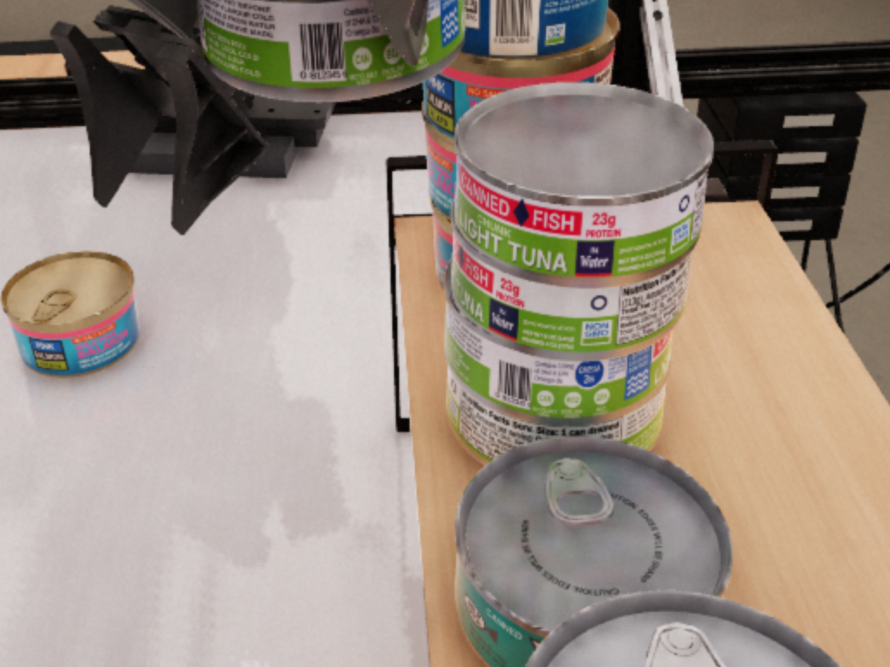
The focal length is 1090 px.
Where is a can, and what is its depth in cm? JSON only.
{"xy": [90, 349], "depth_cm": 69.2}
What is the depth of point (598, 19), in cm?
43.9
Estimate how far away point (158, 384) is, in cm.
69.3
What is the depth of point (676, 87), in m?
0.919
